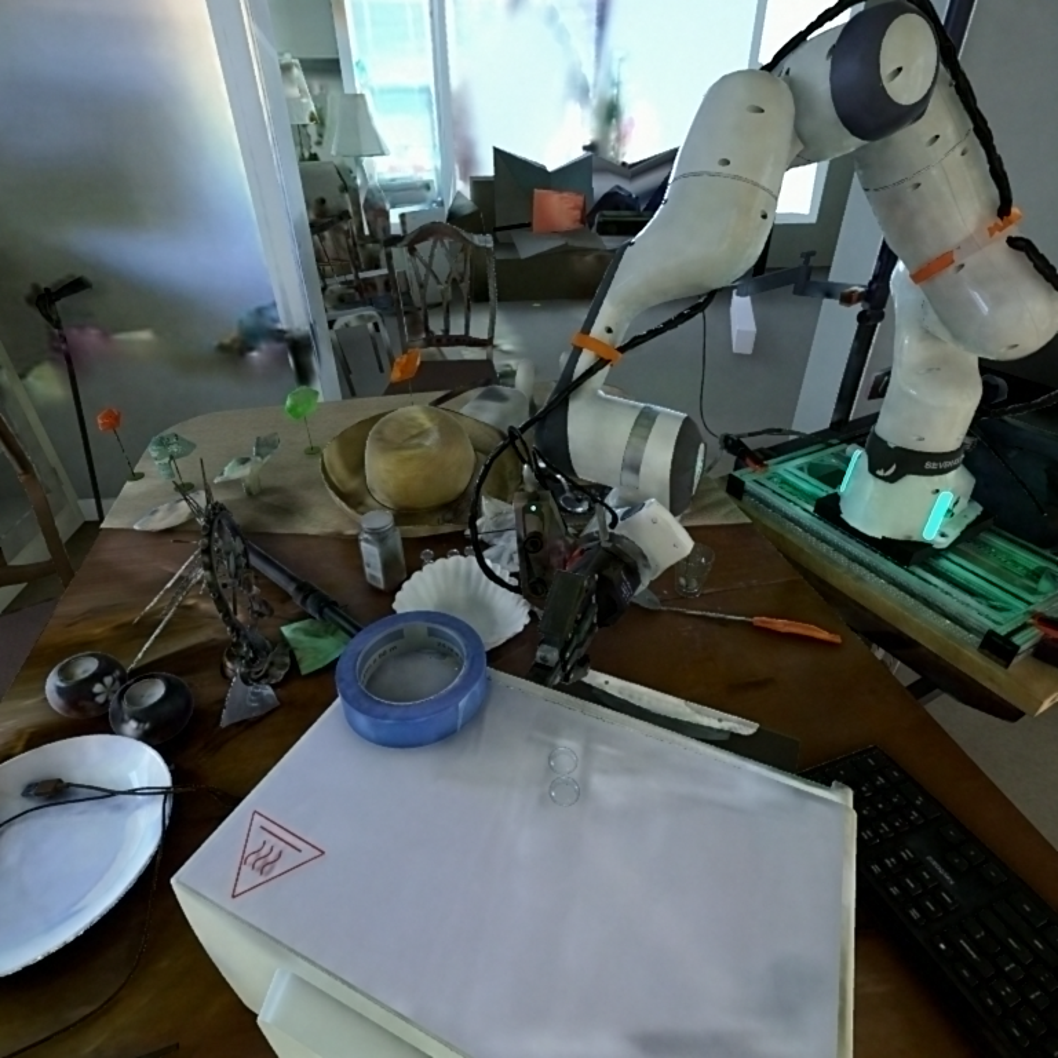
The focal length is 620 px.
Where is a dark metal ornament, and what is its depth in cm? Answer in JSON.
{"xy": [254, 660], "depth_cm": 68.6}
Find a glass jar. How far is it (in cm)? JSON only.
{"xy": [386, 551], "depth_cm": 82.3}
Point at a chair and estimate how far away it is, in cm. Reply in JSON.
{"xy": [17, 459], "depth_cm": 124.3}
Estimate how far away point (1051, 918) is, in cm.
50.6
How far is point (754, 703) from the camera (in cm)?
70.1
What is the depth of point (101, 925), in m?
0.515
